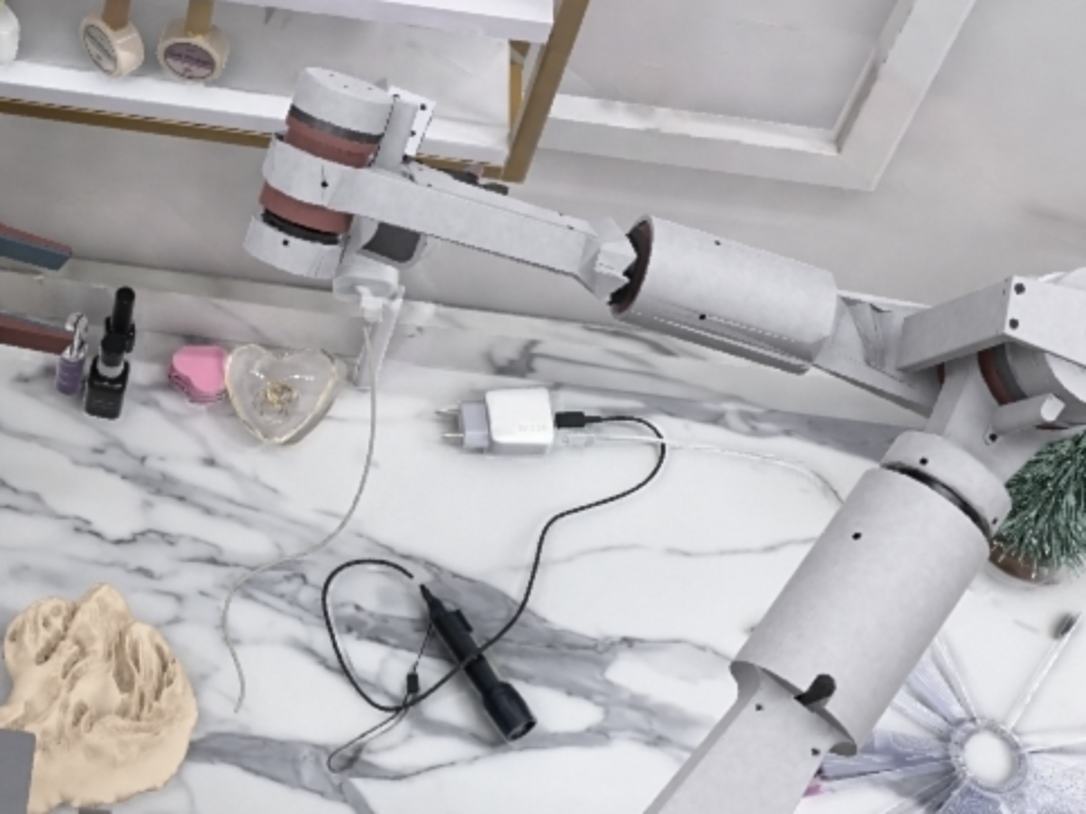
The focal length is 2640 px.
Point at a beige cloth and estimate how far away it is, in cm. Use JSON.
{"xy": [120, 677], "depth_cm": 181.0}
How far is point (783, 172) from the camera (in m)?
1.807
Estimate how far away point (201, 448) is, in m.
1.957
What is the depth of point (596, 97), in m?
1.792
